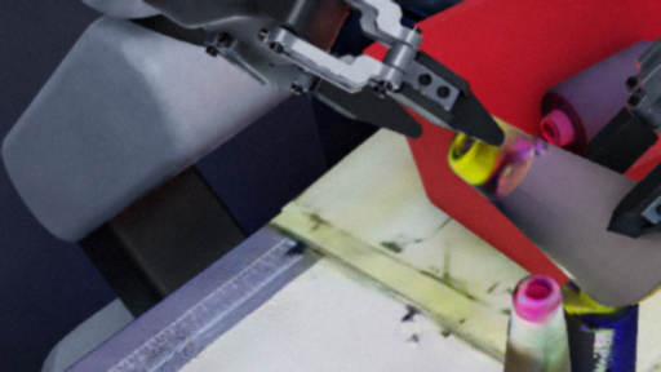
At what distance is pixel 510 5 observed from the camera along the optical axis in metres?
0.948

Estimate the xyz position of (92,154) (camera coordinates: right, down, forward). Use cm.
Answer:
(-22.1, -2.9, 116.9)

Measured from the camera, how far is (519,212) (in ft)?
1.938

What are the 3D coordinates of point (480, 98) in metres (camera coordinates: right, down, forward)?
(0.117, -0.068, 0.980)

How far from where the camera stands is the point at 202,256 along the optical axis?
135.1 centimetres

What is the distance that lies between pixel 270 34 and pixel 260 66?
2.85 inches

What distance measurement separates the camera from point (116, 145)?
1.108 meters

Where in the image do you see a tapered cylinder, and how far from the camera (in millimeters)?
(548, 336), 696 millimeters

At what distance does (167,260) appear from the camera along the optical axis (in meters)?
1.337

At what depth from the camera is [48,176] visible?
51.49 inches

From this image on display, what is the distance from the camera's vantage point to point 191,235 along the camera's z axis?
135.4 cm

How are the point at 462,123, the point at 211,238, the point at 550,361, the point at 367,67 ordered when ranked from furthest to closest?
the point at 211,238 > the point at 550,361 > the point at 462,123 > the point at 367,67

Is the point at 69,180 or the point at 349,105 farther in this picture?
the point at 69,180

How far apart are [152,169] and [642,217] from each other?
57.2 cm

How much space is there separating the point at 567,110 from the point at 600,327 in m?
0.278

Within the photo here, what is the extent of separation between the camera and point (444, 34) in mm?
928

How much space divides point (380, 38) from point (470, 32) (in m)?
0.441

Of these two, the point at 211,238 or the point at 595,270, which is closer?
the point at 595,270
